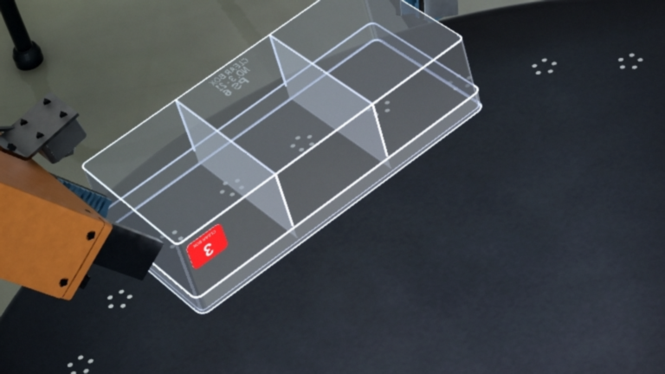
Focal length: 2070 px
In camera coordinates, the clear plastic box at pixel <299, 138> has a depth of 1.13 m.
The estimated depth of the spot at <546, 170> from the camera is 1.24 m.
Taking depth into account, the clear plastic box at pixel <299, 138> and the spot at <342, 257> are 0.12 m apart.
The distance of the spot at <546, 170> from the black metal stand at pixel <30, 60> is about 1.51 m.
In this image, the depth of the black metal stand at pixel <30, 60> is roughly 2.66 m.
